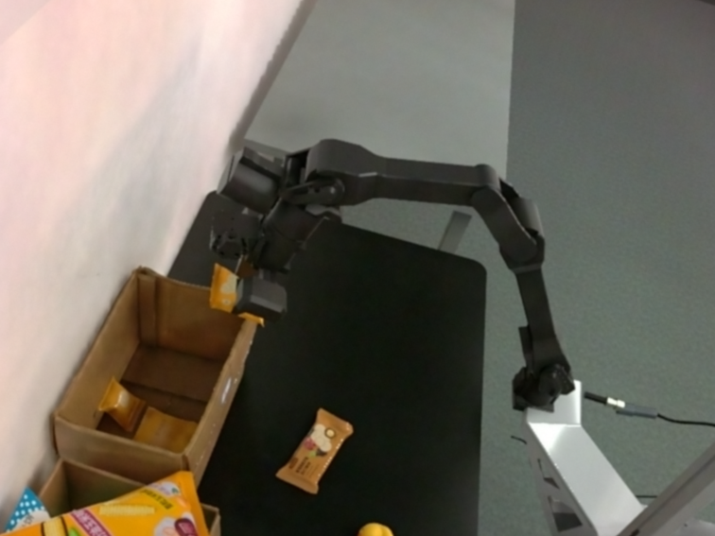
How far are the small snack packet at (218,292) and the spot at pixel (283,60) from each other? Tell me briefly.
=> Around 131.7 cm.
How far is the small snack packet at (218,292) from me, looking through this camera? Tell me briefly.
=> Its depth is about 97.7 cm.
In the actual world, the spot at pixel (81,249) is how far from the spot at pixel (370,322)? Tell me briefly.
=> About 60.2 cm.
